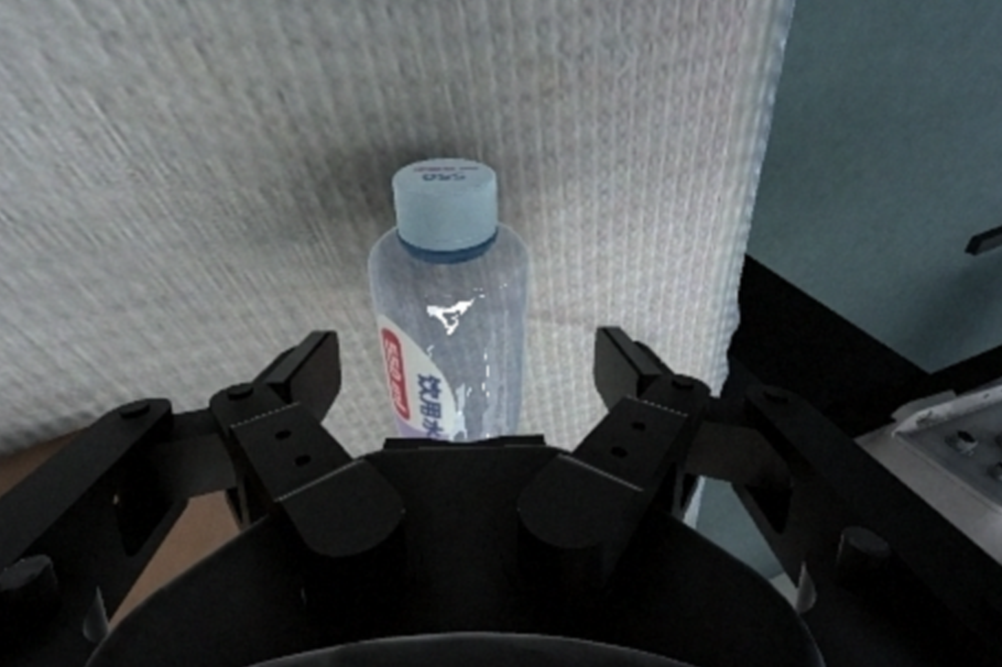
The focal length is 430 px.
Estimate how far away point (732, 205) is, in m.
0.21
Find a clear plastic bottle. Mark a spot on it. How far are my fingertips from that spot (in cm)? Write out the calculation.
Where the fingertips would meet: at (467, 350), depth ≈ 15.0 cm
Clear plastic bottle: at (423, 300), depth ≈ 12.8 cm
Ahead = object depth - fingertip depth = 12.8 - 15.0 = -2.2 cm
Right of the fingertips ≈ -1.2 cm
Down from the fingertips ≈ -1.8 cm
Total distance = √(ahead² + right² + down²) = √((-2.2)² + (-1.2)² + (-1.8)²) = 3.1 cm
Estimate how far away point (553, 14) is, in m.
0.14
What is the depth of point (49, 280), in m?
0.15
